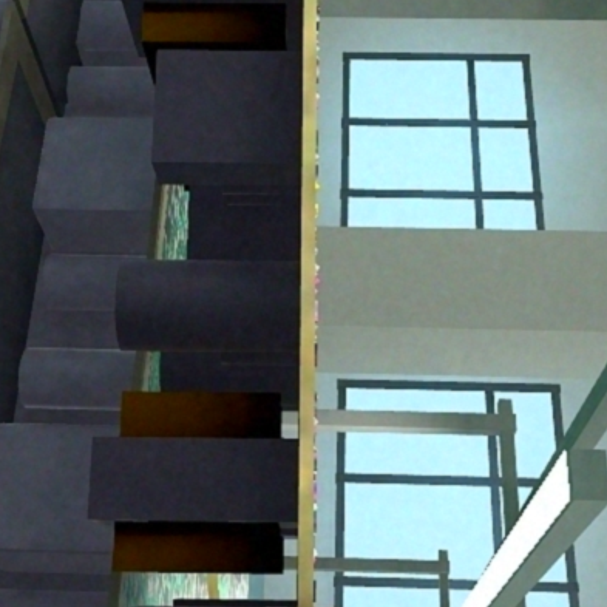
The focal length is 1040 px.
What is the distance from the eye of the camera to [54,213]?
0.223 m

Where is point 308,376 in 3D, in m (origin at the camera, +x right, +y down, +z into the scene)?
(0.000, 0.008, 0.114)

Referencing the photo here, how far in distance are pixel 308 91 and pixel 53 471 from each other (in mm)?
104

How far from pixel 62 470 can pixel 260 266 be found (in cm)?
8.2

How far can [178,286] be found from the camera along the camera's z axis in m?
0.131

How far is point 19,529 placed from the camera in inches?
7.52

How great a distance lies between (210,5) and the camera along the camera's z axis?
0.145 m

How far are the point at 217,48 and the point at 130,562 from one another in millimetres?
70

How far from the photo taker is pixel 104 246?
0.235 m

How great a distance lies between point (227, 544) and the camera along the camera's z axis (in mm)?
126

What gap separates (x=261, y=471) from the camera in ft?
0.415

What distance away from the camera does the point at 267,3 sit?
0.476 feet

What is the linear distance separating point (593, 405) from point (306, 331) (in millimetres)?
1605

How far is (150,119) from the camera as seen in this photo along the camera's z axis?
23.2 cm

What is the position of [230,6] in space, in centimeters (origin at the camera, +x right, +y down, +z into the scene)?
(-1.0, -4.1, 14.5)

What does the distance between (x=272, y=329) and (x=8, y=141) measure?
0.127m

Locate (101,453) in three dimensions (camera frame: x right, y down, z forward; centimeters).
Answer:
(-2.5, 1.8, 12.7)
